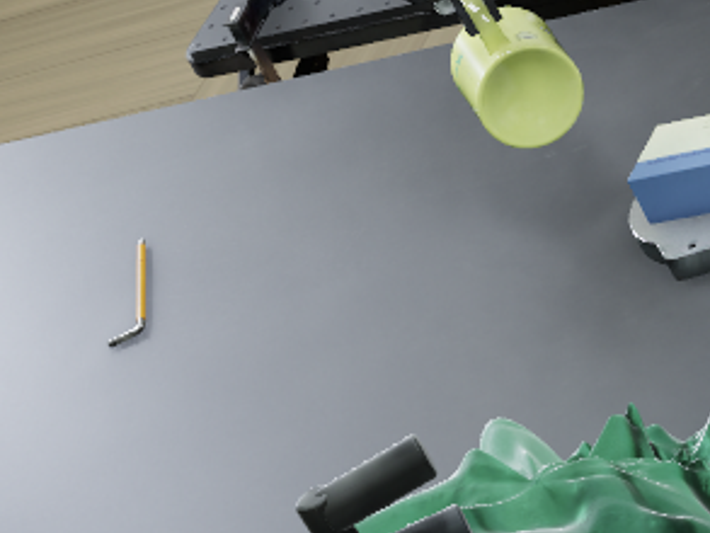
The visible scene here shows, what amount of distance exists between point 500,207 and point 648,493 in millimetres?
801

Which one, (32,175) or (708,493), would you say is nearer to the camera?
(708,493)

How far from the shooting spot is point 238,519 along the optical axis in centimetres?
340.6

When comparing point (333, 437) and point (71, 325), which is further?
point (71, 325)

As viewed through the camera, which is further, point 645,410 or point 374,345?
point 374,345

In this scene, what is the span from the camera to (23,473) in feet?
11.924

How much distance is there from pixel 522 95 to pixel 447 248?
0.192 m

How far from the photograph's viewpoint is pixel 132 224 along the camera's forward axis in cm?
392.1

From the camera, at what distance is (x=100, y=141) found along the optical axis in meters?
4.095

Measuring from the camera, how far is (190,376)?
363.5 centimetres

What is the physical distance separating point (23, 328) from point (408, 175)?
36.7cm

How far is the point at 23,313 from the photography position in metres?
3.877

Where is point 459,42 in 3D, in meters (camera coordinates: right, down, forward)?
(0.081, -0.175, 3.526)

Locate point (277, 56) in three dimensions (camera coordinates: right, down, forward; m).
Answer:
(-0.070, -0.189, 4.075)

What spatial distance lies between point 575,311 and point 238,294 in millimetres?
392

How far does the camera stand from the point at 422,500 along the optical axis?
9.634 feet

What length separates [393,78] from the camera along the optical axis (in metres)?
3.911
